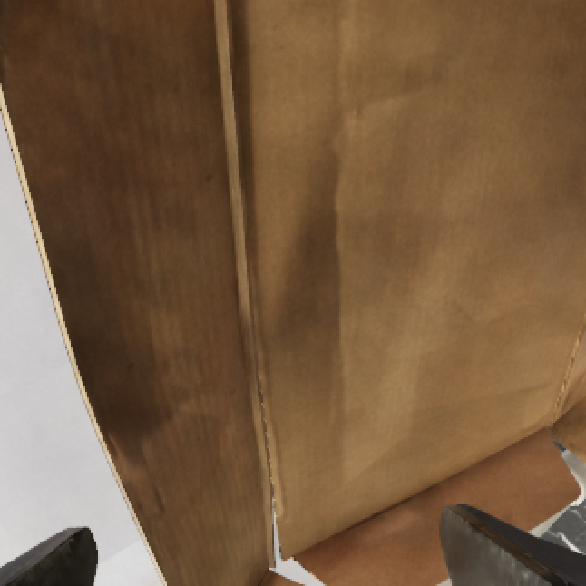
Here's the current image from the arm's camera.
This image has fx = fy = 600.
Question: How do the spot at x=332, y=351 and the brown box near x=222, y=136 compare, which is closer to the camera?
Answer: brown box near x=222, y=136

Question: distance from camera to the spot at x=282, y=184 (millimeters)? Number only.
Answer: 168

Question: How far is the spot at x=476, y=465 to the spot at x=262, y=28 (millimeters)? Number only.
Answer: 256

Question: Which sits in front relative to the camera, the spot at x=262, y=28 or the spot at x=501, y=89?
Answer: spot at x=262, y=28

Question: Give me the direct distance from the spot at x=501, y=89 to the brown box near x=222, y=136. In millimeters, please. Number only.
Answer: 99

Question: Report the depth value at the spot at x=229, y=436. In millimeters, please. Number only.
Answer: 197

